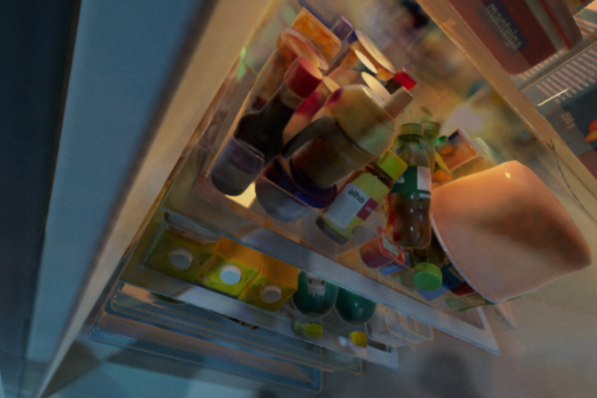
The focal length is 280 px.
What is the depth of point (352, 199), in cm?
31.9
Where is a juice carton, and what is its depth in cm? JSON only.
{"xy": [267, 294], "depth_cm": 44.3}
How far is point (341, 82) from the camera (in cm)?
34.9
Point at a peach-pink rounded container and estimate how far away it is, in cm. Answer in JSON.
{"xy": [515, 231], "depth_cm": 28.9}
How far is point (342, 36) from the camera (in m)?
0.434
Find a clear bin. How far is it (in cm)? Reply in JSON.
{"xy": [323, 233], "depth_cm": 31.2}
